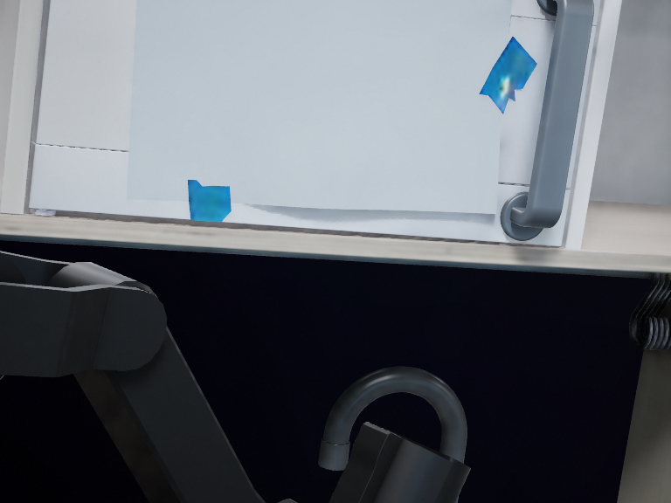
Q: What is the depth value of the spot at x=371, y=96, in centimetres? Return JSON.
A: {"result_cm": 92}
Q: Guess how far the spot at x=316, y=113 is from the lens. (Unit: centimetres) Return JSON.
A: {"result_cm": 91}
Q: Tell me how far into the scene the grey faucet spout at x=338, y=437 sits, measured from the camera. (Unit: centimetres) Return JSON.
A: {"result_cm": 111}
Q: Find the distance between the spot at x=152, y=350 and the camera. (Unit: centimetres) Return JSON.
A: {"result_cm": 72}
